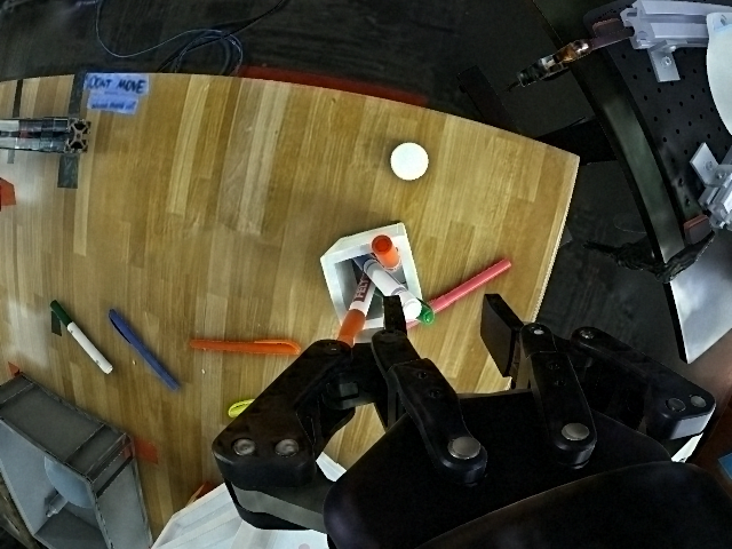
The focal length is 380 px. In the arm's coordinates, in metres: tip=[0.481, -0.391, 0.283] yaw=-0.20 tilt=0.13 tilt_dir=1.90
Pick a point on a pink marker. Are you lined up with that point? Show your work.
Pink marker: pixel (463, 287)
Going straight down, the gripper lands at: (417, 243)
Gap right in the picture ~ 0.047 m
Gap up in the picture ~ -0.044 m
Picture right, in the arm's axes = (cos(yaw), sin(yaw)) = (cos(-0.20), sin(-0.20)) = (0.980, -0.199)
Picture up, in the arm's axes = (-sin(yaw), cos(yaw)) = (0.199, 0.980)
Move = gap right * picture right + gap up * picture up = 0.047 * (0.980, -0.199) + (-0.044) * (0.199, 0.980) = (0.037, -0.052) m
Goal = tip + move = (0.481, -0.391) + (0.037, -0.052) = (0.518, -0.443) m
Distance to move = sqrt(0.037**2 + (-0.052)**2) = 0.064 m
Lined up (within 0.02 m)? 0.064 >= 0.02, so no
